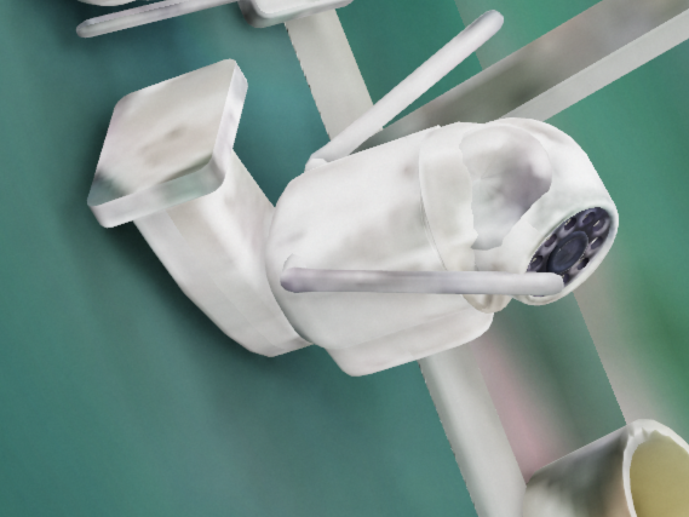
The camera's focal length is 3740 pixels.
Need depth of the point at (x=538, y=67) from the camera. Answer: 1.69 m.
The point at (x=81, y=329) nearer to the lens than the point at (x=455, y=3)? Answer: Yep.
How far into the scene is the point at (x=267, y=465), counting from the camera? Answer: 1.64 m.
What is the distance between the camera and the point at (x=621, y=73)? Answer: 1.70 m.
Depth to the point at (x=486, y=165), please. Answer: 1.58 m.
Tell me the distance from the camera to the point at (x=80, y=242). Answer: 1.61 m.
